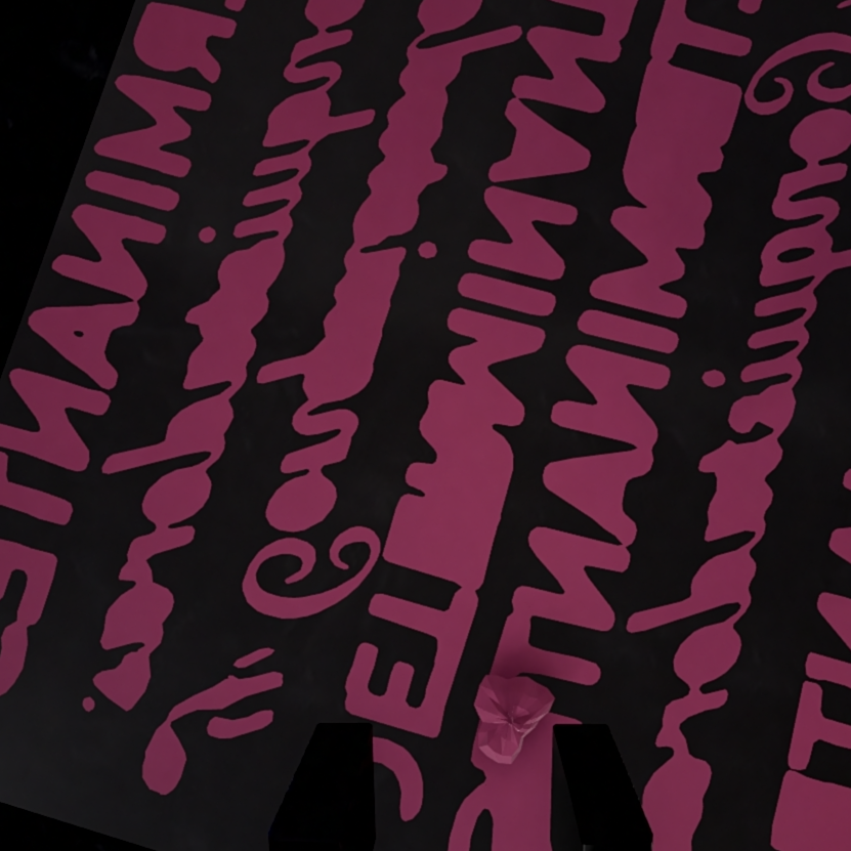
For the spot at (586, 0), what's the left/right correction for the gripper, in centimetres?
Probably 2.7 centimetres to the right.
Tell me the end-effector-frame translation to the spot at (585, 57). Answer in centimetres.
Move the gripper 2.7 centimetres to the right, 12.2 centimetres up and 8.0 centimetres forward.
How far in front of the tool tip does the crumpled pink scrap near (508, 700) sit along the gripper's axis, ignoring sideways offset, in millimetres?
Looks like 36 millimetres.
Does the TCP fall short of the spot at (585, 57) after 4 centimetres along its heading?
Yes
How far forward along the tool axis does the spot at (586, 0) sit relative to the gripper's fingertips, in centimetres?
8.4 centimetres ahead.
